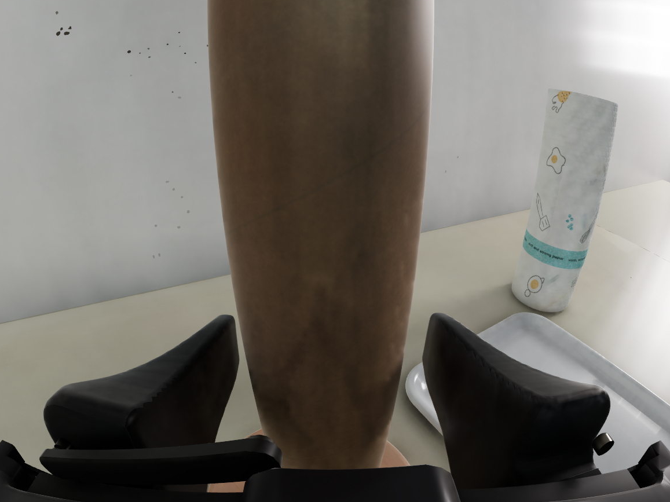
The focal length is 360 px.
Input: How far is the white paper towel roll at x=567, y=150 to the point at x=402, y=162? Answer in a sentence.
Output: It's about 12.8 inches.
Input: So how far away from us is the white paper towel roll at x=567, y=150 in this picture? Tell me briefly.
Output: 11.5 inches, roughly.
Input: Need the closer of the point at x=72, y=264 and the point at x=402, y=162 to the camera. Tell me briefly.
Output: The point at x=402, y=162, by the look of it.
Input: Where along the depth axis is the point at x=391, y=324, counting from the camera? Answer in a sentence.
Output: That's 3.3 inches.
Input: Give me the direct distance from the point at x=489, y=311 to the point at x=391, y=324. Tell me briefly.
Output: Just about 13.2 inches.
